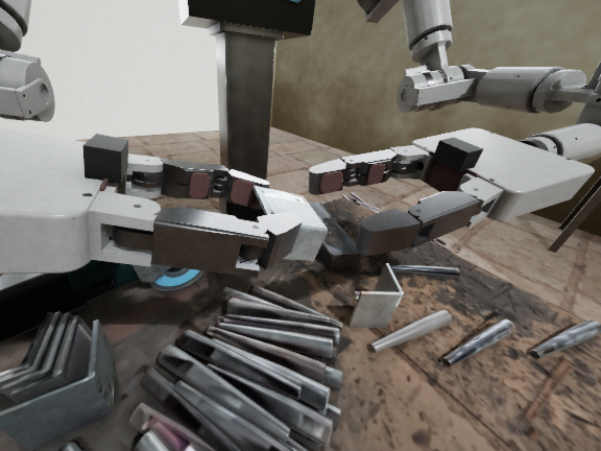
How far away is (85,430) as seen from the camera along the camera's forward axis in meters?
0.223

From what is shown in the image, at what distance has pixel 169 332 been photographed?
32.5cm

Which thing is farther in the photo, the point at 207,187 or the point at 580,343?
the point at 580,343

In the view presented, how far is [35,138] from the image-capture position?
0.613 feet

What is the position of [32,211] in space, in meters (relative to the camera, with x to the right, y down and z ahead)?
(-0.138, -0.007, 0.109)

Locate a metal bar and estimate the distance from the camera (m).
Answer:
(262, 324), 0.328 m

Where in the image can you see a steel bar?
(438, 271)

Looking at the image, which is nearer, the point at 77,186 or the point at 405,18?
the point at 77,186

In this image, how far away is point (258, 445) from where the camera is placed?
0.219m

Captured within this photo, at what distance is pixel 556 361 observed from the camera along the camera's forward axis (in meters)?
0.402

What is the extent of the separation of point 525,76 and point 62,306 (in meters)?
0.833

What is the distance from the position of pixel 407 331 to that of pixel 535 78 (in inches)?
19.18

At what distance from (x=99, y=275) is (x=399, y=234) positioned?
38.2 cm

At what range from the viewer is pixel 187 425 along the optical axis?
0.229 metres

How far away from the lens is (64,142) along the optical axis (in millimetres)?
198

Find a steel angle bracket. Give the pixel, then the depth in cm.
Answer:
(45, 351), 20.7 cm

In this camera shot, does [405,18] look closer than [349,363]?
No

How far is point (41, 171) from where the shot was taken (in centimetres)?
14.4

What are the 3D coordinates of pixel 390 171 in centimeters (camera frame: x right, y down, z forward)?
(12.2, -7.6, 36.7)

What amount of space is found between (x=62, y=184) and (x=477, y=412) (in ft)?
1.544
